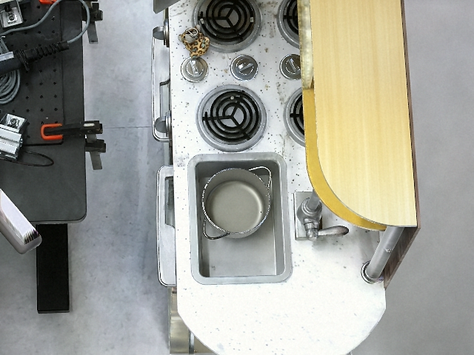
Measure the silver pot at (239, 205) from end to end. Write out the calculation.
True span ≈ 13.3 cm
Opposite edges: (235, 168), (239, 238)
Apparent span = sqrt((239 - 235)^2 + (238 - 168)^2) = 70 px
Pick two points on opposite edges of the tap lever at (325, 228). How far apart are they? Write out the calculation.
True span ≈ 7.3 cm
Opposite edges: (305, 232), (345, 226)
Apparent span = sqrt((345 - 305)^2 + (232 - 226)^2) = 40 px
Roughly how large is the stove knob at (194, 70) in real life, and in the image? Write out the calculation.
True span ≈ 3.5 cm
Opposite edges: (194, 59), (194, 77)
Apparent span = 77 - 59 = 18 px
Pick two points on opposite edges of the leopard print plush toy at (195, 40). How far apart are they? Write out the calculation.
True span ≈ 5.8 cm
Opposite edges: (187, 28), (204, 53)
Apparent span = sqrt((204 - 187)^2 + (53 - 28)^2) = 30 px
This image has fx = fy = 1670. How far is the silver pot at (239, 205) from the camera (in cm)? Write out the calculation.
Depth = focal length * true span / apparent span = 1670 * 13.3 / 70 = 317.3 cm
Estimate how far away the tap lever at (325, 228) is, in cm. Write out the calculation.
Depth = focal length * true span / apparent span = 1670 * 7.3 / 40 = 304.8 cm
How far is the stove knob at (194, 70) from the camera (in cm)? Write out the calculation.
Depth = focal length * true span / apparent span = 1670 * 3.5 / 18 = 324.7 cm
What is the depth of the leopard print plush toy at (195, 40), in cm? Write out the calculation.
Depth = focal length * true span / apparent span = 1670 * 5.8 / 30 = 322.9 cm
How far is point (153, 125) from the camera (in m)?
3.31
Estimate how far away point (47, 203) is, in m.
2.97
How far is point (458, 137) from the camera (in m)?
3.80
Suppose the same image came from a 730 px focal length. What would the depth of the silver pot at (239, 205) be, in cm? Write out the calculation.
Depth = focal length * true span / apparent span = 730 * 13.3 / 70 = 138.7 cm
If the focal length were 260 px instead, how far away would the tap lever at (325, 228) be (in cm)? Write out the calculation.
Depth = focal length * true span / apparent span = 260 * 7.3 / 40 = 47.5 cm
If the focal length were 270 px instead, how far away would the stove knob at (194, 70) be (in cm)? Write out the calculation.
Depth = focal length * true span / apparent span = 270 * 3.5 / 18 = 52.5 cm
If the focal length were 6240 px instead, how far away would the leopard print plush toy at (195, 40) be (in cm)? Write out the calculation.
Depth = focal length * true span / apparent span = 6240 * 5.8 / 30 = 1206.4 cm
